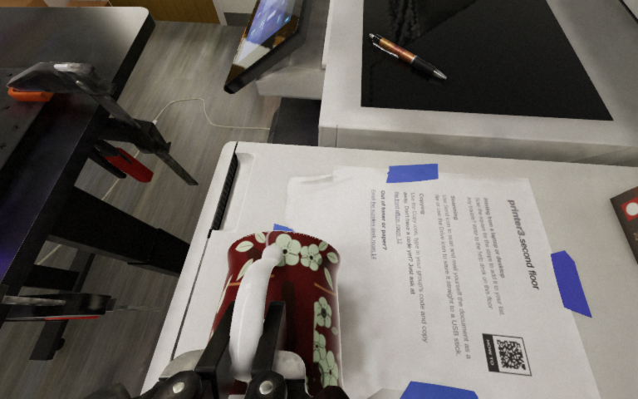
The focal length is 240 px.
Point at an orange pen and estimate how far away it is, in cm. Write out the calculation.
Location: (407, 56)
Endpoints: (369, 37), (444, 75)
Apparent size = √((444 − 369)² + (75 − 37)²) = 84 px
Actual size ≈ 12.9 cm
Distance from the camera = focal length × actual size / apparent size = 240 × 12.9 / 84 = 36.9 cm
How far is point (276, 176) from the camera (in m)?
0.292
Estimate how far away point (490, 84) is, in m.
0.330
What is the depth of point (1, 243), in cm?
20.7
